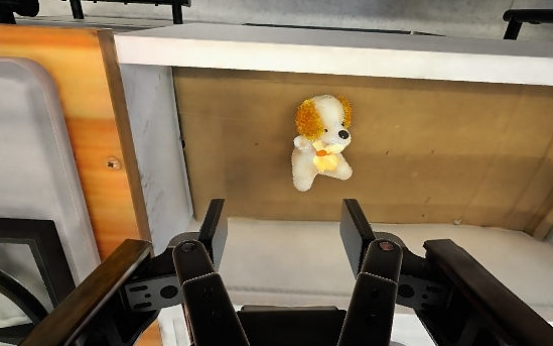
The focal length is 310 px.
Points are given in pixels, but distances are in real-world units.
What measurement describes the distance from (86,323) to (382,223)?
25.4cm

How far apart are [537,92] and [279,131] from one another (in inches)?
7.37

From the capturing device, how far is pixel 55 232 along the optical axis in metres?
0.158

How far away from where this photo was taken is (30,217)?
15.6 cm

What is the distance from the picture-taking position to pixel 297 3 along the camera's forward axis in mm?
619

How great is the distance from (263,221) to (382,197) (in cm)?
10.9

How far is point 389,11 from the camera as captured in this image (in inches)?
24.56

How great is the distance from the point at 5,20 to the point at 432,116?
0.285 metres

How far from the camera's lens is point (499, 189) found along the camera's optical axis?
26.6 centimetres

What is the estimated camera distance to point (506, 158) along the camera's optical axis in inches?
9.83

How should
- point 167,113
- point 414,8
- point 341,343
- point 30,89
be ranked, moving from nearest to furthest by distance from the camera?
point 341,343
point 30,89
point 167,113
point 414,8

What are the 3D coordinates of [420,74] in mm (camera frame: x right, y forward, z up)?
(68, 145, 46)

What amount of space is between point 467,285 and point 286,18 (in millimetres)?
645

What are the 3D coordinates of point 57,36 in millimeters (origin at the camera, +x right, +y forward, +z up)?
(-92, 129, 57)

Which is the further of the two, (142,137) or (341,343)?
(142,137)

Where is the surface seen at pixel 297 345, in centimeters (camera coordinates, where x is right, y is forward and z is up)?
(0.6, 8.1, -4.5)

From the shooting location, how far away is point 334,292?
218 millimetres

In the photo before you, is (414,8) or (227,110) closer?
(227,110)

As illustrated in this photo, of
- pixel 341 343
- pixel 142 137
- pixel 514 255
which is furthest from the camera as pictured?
pixel 514 255

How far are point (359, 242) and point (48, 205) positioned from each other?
0.149 meters

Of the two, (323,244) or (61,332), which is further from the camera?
(323,244)

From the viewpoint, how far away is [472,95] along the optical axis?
0.729 ft

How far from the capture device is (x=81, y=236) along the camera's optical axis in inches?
6.49
